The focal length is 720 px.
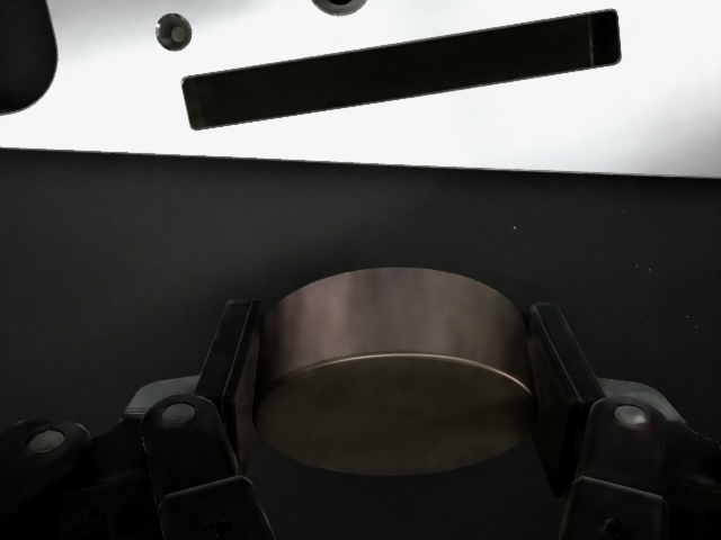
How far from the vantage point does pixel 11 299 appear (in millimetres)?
192

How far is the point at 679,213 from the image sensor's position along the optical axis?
18.9 centimetres

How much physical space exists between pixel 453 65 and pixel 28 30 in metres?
0.10

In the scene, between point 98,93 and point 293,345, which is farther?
point 98,93

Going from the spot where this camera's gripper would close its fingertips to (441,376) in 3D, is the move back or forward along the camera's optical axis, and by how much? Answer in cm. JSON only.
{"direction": "back", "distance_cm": 3.9}

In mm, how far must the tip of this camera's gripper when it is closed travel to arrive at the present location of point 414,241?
37

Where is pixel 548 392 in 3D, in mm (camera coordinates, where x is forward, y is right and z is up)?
(131, 34, -22)

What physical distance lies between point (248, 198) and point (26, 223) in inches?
2.30

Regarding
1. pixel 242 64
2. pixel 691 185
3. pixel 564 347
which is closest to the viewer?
pixel 564 347

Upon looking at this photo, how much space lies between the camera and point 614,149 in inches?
6.45

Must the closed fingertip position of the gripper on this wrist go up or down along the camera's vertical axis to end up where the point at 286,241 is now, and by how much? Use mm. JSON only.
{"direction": "up", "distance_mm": 21}

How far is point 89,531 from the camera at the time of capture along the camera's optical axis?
0.353 ft

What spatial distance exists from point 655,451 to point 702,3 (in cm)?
10.5

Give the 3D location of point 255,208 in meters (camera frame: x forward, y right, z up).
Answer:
(0.188, -0.027, 0.016)

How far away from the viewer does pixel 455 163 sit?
16.4cm

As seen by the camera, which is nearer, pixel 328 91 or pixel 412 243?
pixel 328 91

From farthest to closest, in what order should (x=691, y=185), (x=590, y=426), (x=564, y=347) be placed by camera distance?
(x=691, y=185) → (x=564, y=347) → (x=590, y=426)

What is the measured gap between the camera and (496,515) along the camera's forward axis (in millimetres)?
207

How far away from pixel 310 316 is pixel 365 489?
0.317 ft

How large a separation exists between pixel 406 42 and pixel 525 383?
0.08m

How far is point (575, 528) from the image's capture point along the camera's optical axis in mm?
84

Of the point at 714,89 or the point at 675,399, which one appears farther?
the point at 675,399

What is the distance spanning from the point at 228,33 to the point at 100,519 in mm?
103

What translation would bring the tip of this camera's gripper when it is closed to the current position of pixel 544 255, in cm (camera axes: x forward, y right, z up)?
(3.1, 4.2, 1.7)

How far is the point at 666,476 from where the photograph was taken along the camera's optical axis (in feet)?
0.33

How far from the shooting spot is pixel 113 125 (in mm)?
162

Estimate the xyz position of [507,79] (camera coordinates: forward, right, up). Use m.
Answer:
(0.161, 0.033, 0.043)
